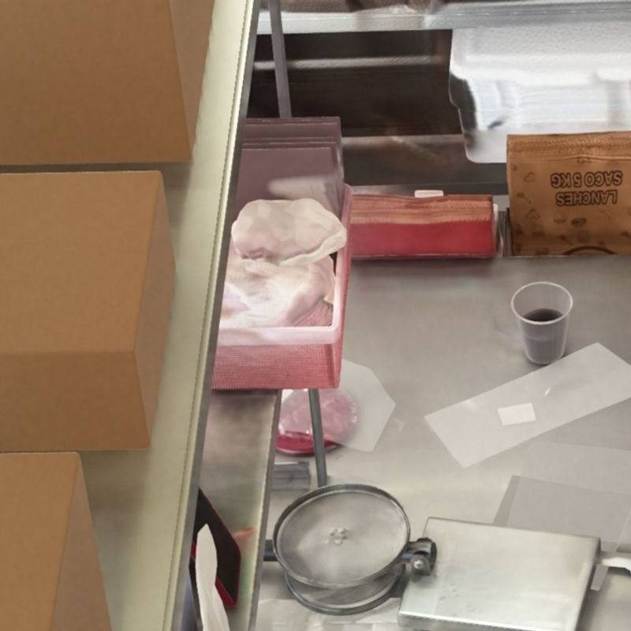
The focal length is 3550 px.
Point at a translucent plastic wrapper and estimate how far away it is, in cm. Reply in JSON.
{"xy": [534, 403], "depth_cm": 427.3}
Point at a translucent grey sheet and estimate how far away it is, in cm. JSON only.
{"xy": [543, 489], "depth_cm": 416.0}
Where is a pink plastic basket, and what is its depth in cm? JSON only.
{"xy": [302, 371], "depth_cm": 368.5}
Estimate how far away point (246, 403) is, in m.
3.70
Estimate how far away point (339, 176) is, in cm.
378.0
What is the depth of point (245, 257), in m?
3.72
